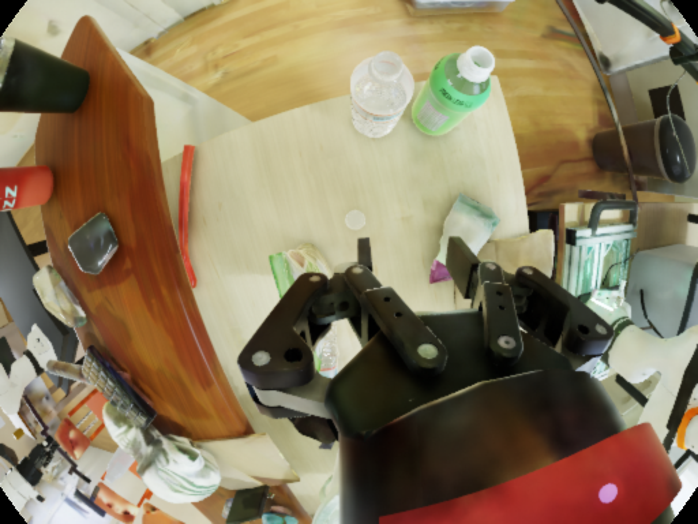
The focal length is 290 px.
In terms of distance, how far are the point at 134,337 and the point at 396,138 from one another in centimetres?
49.4

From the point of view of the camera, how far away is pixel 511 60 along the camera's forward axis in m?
1.071

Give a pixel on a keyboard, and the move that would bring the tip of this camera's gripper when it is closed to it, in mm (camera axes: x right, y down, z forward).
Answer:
[132,404], offset (-371, 228, 142)

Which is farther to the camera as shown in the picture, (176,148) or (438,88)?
(176,148)

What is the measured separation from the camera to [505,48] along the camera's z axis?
3.459 feet

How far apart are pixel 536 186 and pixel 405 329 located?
1565 millimetres

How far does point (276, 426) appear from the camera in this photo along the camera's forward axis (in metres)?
0.536

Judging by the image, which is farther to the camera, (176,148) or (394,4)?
(394,4)

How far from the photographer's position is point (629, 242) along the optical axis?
0.499m

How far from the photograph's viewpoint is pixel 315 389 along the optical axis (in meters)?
0.080

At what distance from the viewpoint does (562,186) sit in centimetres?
123.2

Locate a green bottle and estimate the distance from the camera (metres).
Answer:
(456, 96), 0.230 metres

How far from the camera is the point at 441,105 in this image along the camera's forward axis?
26.1 cm

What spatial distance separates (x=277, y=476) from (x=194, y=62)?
1.753 metres

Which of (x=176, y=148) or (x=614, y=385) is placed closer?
(x=176, y=148)

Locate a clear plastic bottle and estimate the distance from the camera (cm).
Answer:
(379,109), 24.7 cm

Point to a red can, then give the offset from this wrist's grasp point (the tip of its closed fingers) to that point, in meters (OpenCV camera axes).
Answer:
(38, 178), offset (-0.511, -0.121, 0.063)

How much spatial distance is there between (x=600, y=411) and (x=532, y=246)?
1.562 feet

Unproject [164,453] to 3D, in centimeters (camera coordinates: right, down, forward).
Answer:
(-28.2, 29.2, 30.2)

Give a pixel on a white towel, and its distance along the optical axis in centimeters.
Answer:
[165, 466], 29.6 centimeters

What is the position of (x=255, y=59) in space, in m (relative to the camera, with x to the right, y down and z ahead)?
(-0.462, -1.001, 1.113)

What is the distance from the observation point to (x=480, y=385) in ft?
0.144
